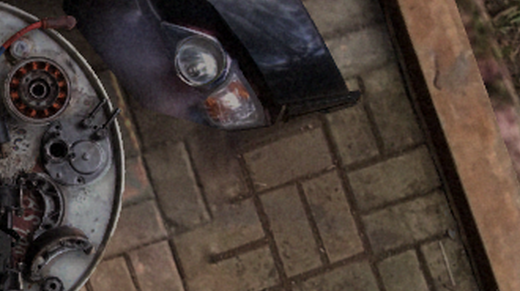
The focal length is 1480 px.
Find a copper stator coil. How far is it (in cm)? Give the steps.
Pixel: (38, 101)
Edges: (1, 91), (70, 91)
Span in the image = 70 − 1 = 69 px
Real span ≈ 11.0 cm
Distance from the camera = focal length × real span / span in the image = 1480 × 11.0 / 69 = 235.9 cm
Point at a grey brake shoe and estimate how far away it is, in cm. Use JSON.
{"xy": [49, 197], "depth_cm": 235.2}
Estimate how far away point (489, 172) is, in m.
3.254
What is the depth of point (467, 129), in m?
3.255
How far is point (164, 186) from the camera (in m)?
3.266
